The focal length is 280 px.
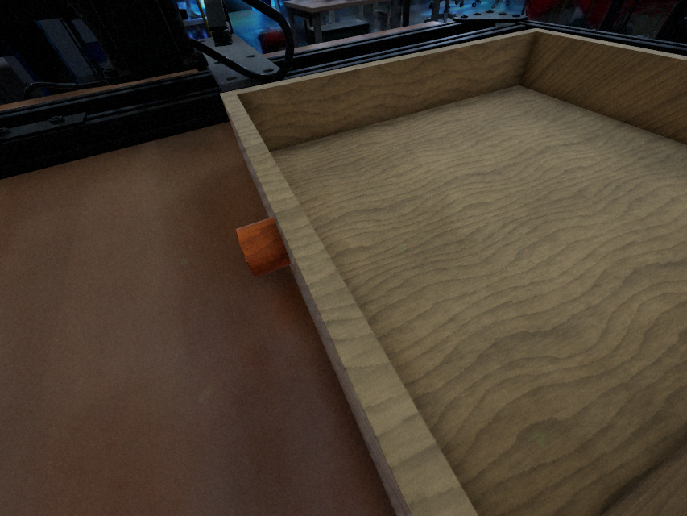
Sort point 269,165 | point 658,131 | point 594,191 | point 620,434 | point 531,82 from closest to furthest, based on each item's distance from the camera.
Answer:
point 620,434
point 269,165
point 594,191
point 658,131
point 531,82

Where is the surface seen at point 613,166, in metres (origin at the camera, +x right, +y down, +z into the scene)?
(0.142, -0.048, 0.142)

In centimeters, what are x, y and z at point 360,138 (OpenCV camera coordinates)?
(1.2, -7.9, 18.4)

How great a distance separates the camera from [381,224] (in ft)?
0.417

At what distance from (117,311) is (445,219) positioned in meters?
0.141

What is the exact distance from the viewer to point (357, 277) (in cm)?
10.8

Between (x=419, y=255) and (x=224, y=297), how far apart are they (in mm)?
80

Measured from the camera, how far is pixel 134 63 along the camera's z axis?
0.602 feet

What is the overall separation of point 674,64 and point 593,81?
0.039 meters

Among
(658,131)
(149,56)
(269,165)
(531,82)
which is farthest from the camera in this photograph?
(531,82)

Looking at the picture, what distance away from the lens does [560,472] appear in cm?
6.5

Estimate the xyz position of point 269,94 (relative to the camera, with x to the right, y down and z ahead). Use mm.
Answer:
(-41, -91, 159)

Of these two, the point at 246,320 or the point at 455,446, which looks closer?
the point at 455,446

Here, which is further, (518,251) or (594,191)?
(594,191)

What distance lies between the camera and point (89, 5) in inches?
6.73

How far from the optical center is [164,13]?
7.31 inches

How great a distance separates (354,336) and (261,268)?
0.051 metres

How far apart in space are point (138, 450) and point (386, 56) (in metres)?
0.306

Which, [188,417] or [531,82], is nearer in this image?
[188,417]

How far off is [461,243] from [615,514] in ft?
0.277

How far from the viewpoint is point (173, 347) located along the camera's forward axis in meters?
0.100

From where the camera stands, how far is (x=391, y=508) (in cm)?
6.7

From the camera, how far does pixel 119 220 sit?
0.499ft
